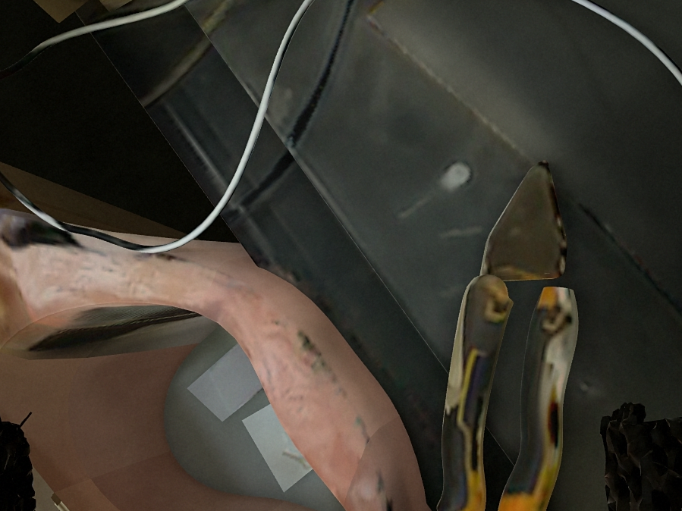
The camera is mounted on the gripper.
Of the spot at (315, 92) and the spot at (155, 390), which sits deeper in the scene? The spot at (155, 390) lies farther out.
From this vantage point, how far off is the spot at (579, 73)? Roughly 0.328 m.
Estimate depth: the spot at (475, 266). About 0.321 m.
